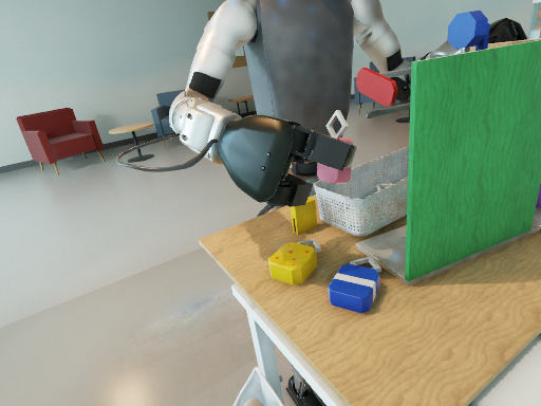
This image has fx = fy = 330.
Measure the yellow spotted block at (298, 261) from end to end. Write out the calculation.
Actual size ~ 5.9 cm
Edge pixels: (269, 267), (316, 259)
Size in pixels = sqrt((316 - 269)**2 + (267 - 259)**2) = 48 px
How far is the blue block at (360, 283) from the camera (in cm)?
33.0
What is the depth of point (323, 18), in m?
0.592
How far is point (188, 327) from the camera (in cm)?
142.5
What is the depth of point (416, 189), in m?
0.306
